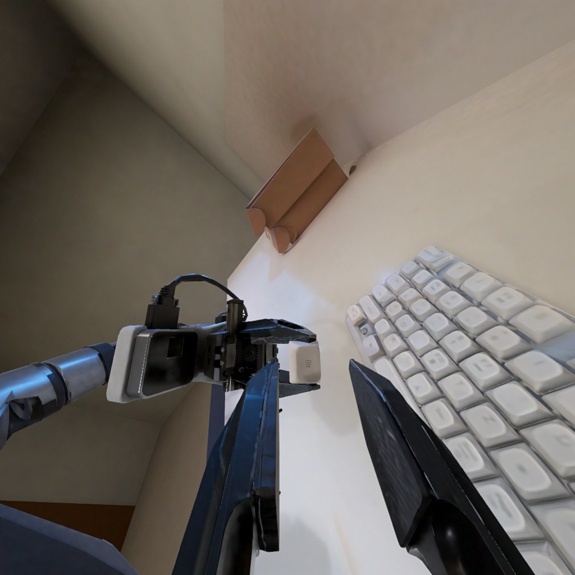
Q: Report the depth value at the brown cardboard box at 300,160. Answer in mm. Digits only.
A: 465
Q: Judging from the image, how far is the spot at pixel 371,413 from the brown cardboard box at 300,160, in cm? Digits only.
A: 55
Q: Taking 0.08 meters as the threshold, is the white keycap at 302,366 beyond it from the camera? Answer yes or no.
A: yes
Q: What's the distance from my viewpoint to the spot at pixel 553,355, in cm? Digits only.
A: 10
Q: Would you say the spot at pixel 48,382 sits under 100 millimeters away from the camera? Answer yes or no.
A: no
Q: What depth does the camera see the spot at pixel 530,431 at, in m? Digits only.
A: 0.09
